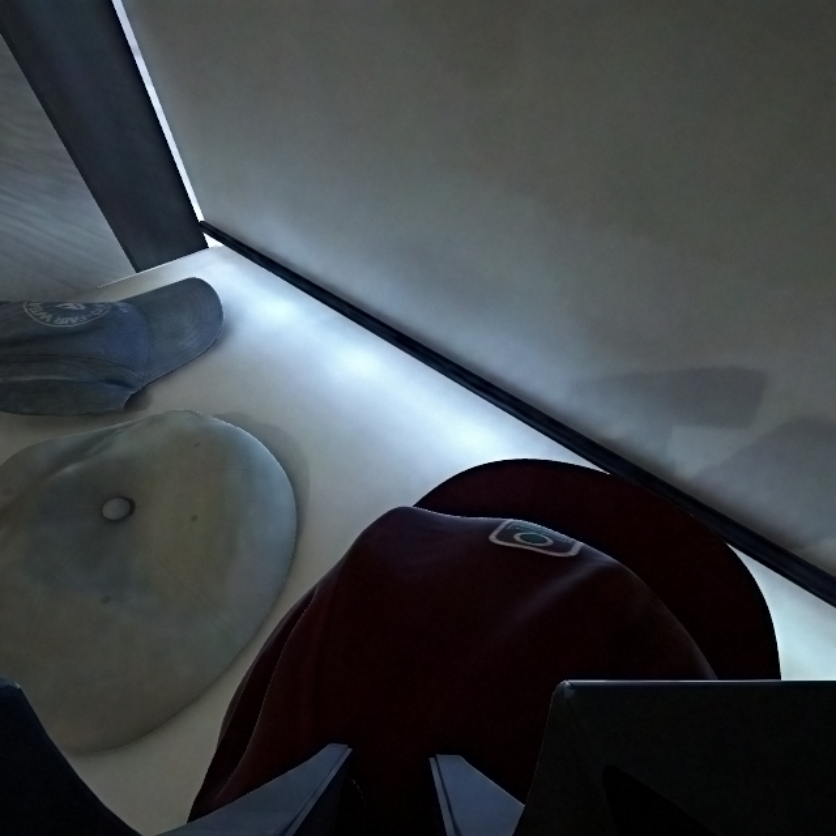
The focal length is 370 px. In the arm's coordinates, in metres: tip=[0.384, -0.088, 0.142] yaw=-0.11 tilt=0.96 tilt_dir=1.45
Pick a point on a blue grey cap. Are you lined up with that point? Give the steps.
Blue grey cap: at (94, 340)
Where the gripper would land, going straight down: (401, 743)
Error right in the image ≈ -0.297 m
Error up in the image ≈ 0.288 m
Image right, in the arm's axes = (cos(yaw), sin(yaw)) = (cos(-0.11), sin(-0.11)) = (0.994, -0.110)
Image up, in the arm's axes = (-sin(yaw), cos(yaw)) = (0.110, 0.994)
Move = error right × image right + error up × image up = -0.297 × (0.994, -0.110) + 0.288 × (0.110, 0.994) = (-0.264, 0.319) m
Goal = tip + move = (0.384, -0.088) + (-0.264, 0.319) = (0.120, 0.231) m
Length of the move = √((-0.264)² + 0.319²) = 0.414 m
Lined up (within 0.02 m)? 0.414 ≥ 0.02, so no
